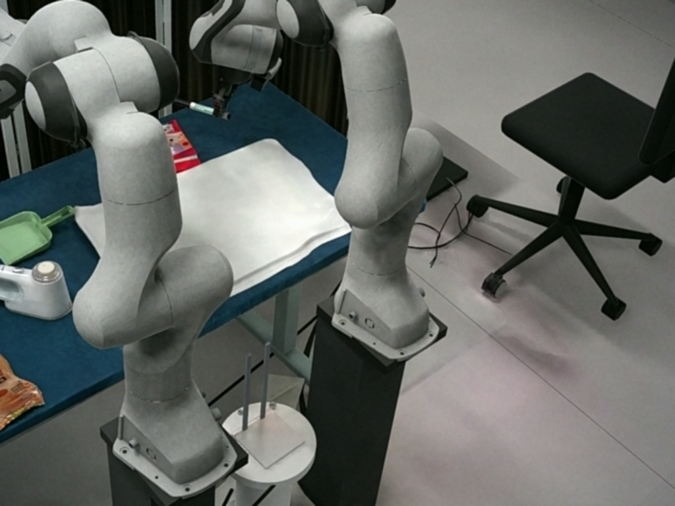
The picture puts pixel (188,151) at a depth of 2.39 meters.
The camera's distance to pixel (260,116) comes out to 2.54 meters.
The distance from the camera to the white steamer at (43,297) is 1.95 meters.
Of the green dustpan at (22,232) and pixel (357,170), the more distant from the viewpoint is the green dustpan at (22,232).
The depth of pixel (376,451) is 2.35 meters.
